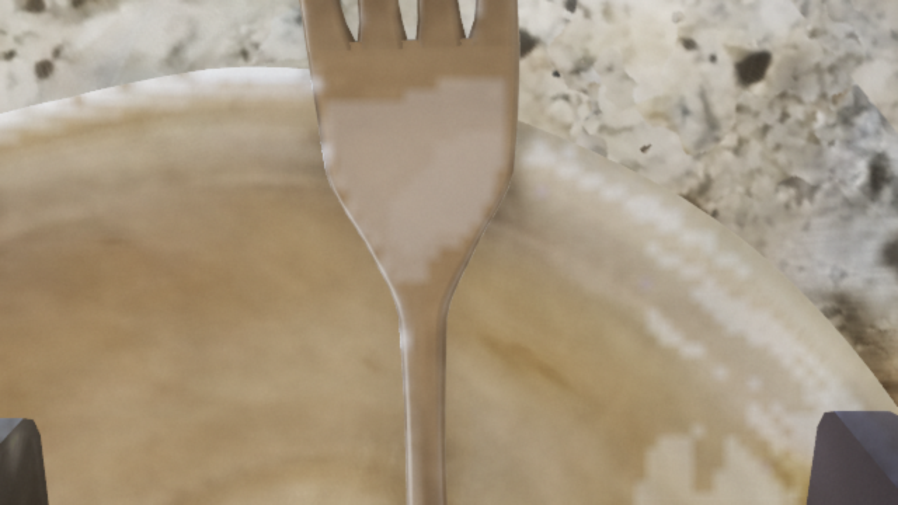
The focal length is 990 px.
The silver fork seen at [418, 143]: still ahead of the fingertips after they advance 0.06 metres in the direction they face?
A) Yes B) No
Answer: B) No
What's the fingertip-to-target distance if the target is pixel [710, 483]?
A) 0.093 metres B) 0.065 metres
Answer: B) 0.065 metres
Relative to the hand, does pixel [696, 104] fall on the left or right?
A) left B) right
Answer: B) right
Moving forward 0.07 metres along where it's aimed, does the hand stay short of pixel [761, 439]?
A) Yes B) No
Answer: B) No
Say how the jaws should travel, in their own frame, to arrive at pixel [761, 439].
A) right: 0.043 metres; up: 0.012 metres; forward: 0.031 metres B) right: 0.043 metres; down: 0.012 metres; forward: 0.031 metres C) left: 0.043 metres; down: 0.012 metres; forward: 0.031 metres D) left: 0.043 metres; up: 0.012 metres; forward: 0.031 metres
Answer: B) right: 0.043 metres; down: 0.012 metres; forward: 0.031 metres
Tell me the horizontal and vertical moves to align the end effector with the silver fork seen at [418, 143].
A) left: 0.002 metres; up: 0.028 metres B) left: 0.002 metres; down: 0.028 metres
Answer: A) left: 0.002 metres; up: 0.028 metres
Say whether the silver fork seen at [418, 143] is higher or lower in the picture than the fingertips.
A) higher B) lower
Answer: A) higher
